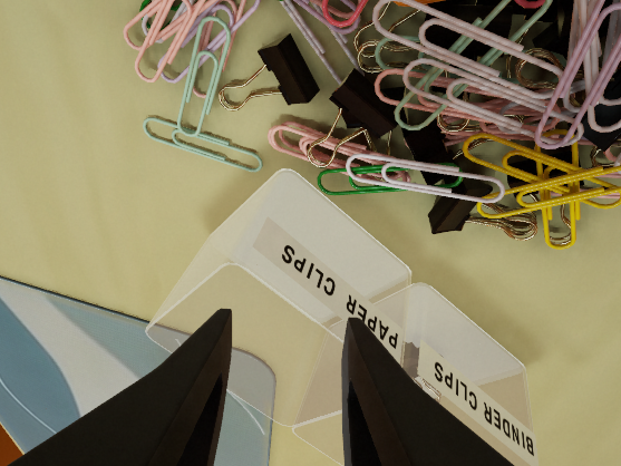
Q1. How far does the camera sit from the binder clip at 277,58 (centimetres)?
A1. 14.6 cm

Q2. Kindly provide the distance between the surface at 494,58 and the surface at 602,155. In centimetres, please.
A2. 5.5 cm

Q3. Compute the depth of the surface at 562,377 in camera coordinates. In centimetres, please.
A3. 21.8 cm

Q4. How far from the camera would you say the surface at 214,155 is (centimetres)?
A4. 18.4 cm

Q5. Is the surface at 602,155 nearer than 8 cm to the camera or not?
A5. No

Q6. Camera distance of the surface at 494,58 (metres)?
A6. 0.117 m

